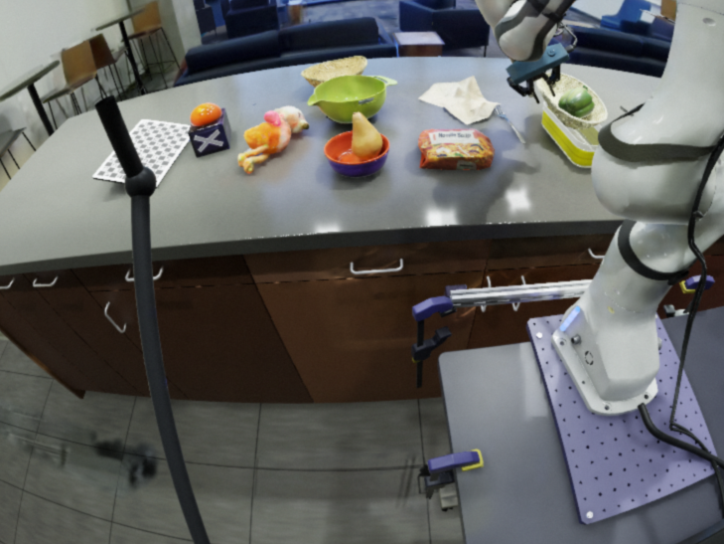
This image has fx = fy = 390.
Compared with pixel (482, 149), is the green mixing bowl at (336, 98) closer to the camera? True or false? False
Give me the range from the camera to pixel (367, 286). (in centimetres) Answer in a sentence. The depth is 85.3 centimetres.
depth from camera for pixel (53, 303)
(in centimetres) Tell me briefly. Approximately 93.2 centimetres.
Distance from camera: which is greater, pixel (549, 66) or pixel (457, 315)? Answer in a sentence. I think pixel (457, 315).
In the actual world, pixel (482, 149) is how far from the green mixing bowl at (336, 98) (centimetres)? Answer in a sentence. I'd say 45.5 centimetres.
